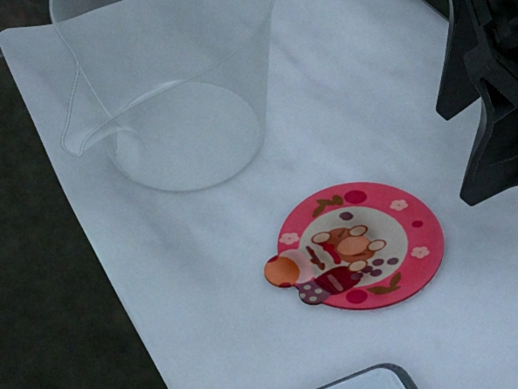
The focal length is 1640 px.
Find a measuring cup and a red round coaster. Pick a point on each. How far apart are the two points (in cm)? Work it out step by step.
Measuring cup: pixel (137, 68), depth ≈ 120.7 cm
Red round coaster: pixel (341, 246), depth ≈ 112.0 cm
Difference in the image plane ≈ 19.9 cm
Depth difference = 120.7 − 112.0 = 8.7 cm
Straight-line distance = √(difference in the image plane² + depth difference²) = √(19.9² + 8.7²) = 21.7 cm
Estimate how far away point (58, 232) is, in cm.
207.3
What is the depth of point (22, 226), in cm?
208.1
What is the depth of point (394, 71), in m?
1.229
